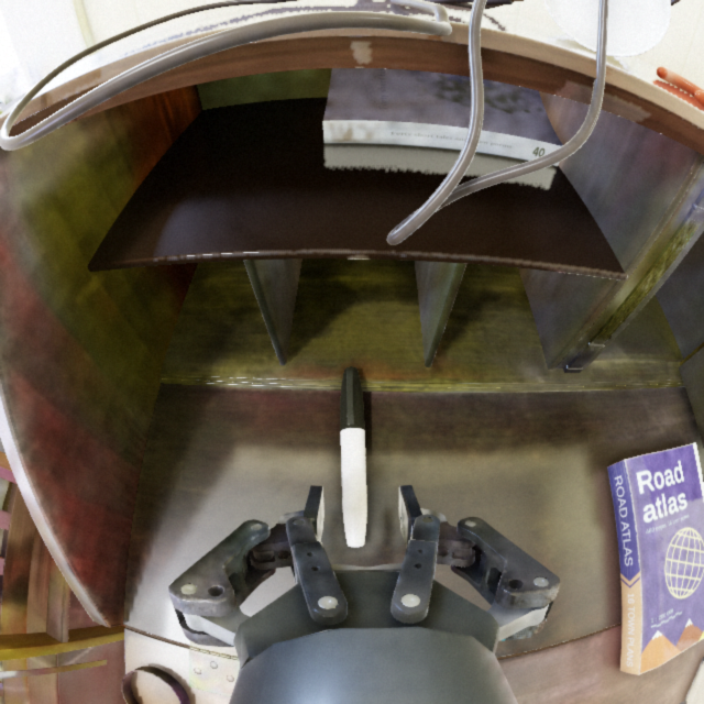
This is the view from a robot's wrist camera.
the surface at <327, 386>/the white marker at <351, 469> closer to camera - The white marker at <351, 469>
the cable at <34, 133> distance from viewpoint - 53mm
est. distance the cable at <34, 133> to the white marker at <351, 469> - 246mm
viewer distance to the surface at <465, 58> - 91mm
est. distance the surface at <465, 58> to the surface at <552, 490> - 289mm
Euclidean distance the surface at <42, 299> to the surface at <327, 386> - 220mm
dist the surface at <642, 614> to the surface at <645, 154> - 328mm
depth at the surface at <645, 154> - 142mm
